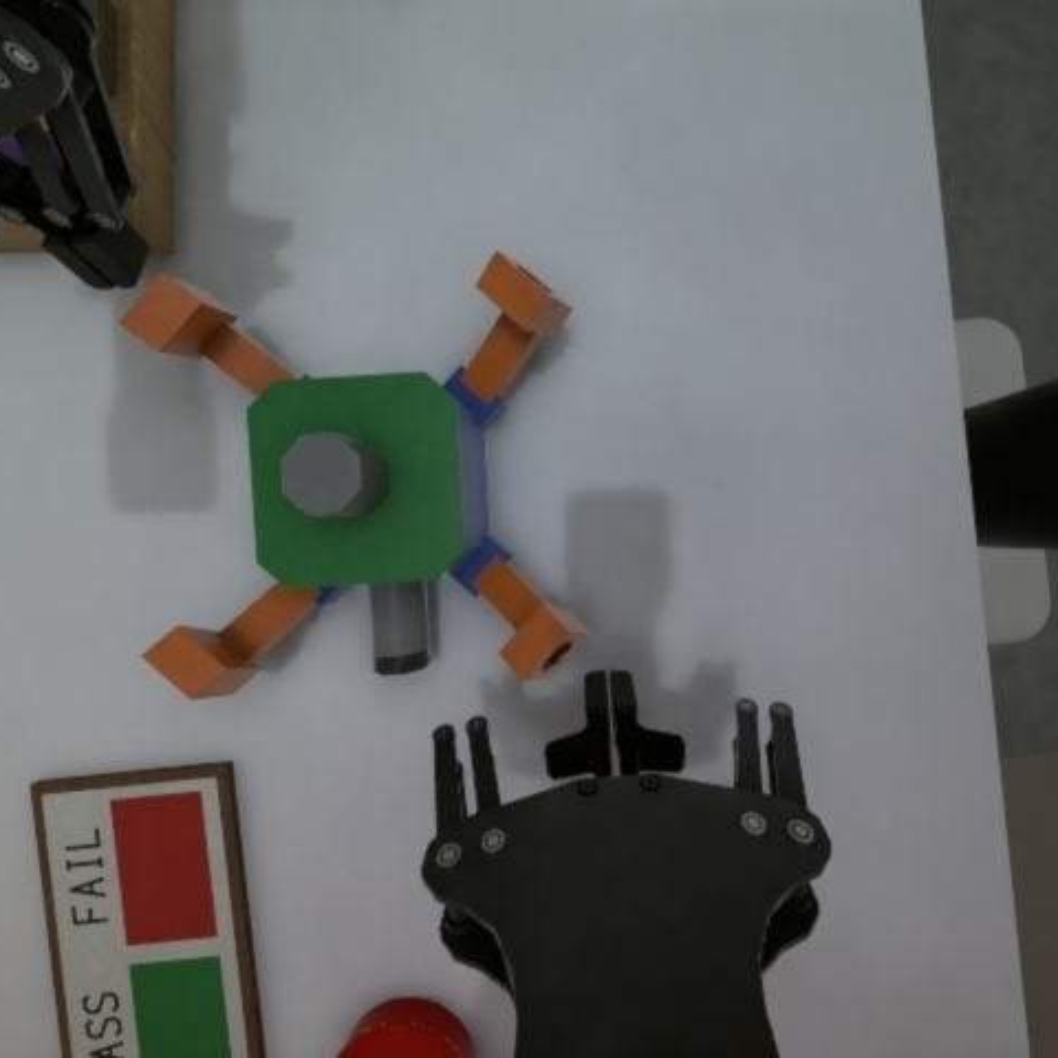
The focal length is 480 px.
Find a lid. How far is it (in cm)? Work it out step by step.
Pixel: (400, 508)
Endpoints: (251, 486), (462, 473)
Size in pixels = √((462 - 251)² + (486 - 473)²) = 211 px
Physical size ≈ 7.1 cm
Depth = focal length · physical size / size in pixels = 480 · 7.1 / 211 = 16.2 cm
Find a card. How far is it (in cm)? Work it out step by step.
Pixel: (166, 931)
Endpoints: (46, 930), (248, 907)
Size in pixels = √((248 - 46)² + (930 - 907)²) = 203 px
Physical size ≈ 8.8 cm
Depth = focal length · physical size / size in pixels = 480 · 8.8 / 203 = 20.8 cm
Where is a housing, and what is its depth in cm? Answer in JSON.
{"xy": [521, 296], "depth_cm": 15.4}
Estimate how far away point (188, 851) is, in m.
0.205
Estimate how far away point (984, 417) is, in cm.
37.5
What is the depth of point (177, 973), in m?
0.206
